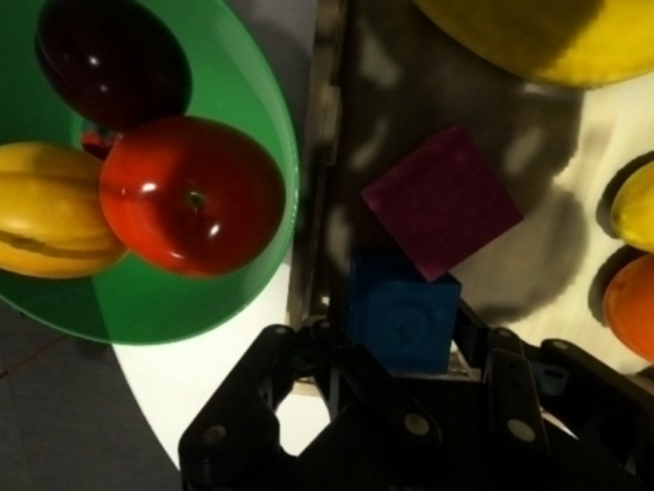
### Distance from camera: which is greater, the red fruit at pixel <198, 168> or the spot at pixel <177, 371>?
The spot at pixel <177, 371>.

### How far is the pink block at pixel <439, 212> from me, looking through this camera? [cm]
Approximately 12.7cm.

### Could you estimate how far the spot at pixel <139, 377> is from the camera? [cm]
Approximately 23.4cm.

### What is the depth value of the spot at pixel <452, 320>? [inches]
Approximately 5.4in.

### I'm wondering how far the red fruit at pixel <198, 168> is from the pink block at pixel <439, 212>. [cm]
Approximately 10.7cm.

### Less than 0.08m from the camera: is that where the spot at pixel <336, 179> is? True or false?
False.

